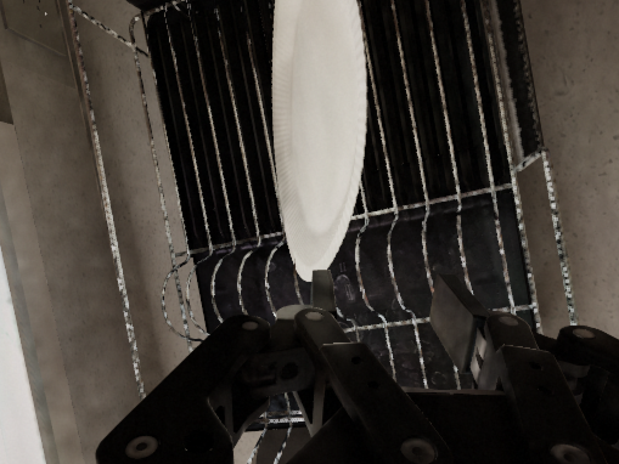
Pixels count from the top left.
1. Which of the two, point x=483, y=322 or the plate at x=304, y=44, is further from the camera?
When point x=483, y=322 and the plate at x=304, y=44 are compared by camera distance, the farther is the plate at x=304, y=44.
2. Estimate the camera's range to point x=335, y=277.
Looking through the camera, point x=335, y=277 is about 407 millimeters away.
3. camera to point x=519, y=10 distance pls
Relative to the camera, point x=519, y=10 sits at a depth of 276 millimeters.
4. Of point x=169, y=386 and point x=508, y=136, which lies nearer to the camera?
Comparing how far point x=169, y=386 and point x=508, y=136 are from the camera, the nearer is point x=169, y=386.
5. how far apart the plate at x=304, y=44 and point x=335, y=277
As the crow flies, the plate at x=304, y=44 to point x=335, y=277 is 198 millimeters.
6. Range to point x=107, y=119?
The distance between the lens and point x=107, y=119 is 545 millimeters.
